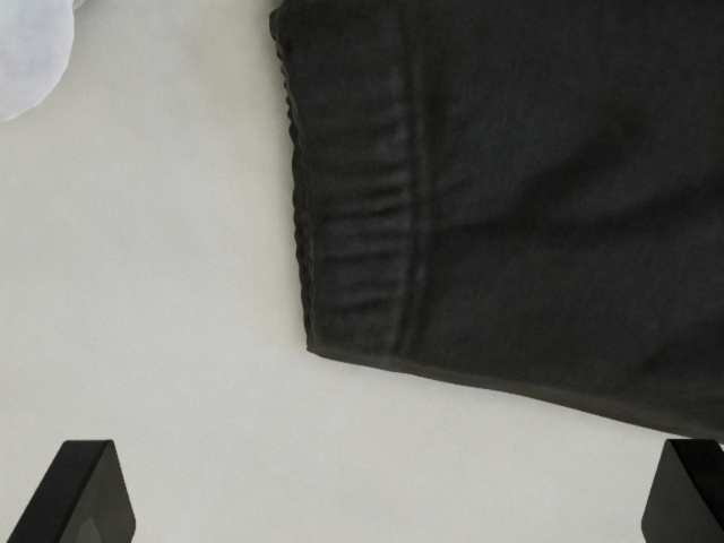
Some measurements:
lateral gap from the fingertips to the spot at pixel column 121, row 290 (mm; positive means right) ... -88
lateral correction for the spot at pixel column 45, row 10 ... left
forward fingertip travel left to the spot at pixel column 45, row 10 (mm) ... 40
Up/down to aim the gripper at the spot at pixel column 45, row 10 (camera frame) ... up
lateral and vertical end effector move to the spot at pixel column 160, row 492 (mm; positive means right and up) ... -101, -161
